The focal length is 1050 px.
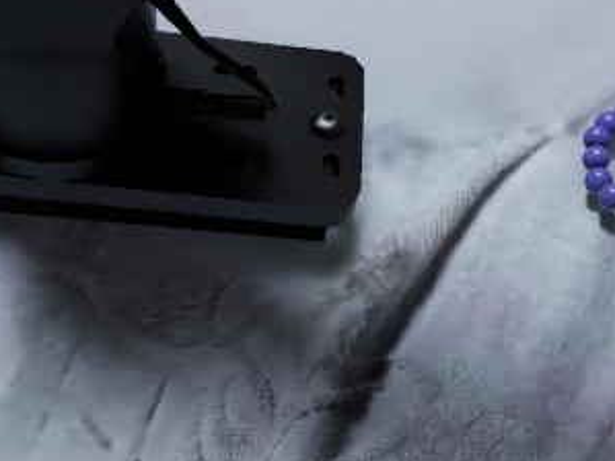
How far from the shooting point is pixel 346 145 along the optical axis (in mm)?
347

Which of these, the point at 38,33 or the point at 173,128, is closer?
the point at 38,33

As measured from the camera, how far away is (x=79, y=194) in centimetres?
33.2

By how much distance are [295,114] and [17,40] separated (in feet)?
0.359

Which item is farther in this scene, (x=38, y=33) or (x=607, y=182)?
(x=607, y=182)

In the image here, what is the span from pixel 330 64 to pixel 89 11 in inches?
4.78

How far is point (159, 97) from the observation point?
1.096ft

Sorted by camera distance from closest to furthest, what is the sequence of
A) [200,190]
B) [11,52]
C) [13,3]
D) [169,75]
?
[13,3], [11,52], [200,190], [169,75]

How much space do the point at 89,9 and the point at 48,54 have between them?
31 mm

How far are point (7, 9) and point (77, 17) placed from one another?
0.017 meters

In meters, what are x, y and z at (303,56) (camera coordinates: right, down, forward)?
(-0.001, -0.061, 0.368)

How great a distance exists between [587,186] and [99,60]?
0.581 ft

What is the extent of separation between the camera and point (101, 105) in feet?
1.024

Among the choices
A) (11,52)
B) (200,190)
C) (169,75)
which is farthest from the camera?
(169,75)

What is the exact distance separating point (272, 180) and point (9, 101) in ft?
0.275

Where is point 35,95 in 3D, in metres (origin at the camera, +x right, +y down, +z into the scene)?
(-0.078, -0.039, 0.301)

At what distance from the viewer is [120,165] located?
33.3 cm

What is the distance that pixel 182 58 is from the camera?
36.2 centimetres

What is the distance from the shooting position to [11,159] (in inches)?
12.64

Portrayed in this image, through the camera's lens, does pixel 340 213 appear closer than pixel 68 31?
No

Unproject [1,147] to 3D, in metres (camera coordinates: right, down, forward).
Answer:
(-0.094, -0.025, 0.322)

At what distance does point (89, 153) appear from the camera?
0.326 meters

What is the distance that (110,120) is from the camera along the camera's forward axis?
1.048 ft
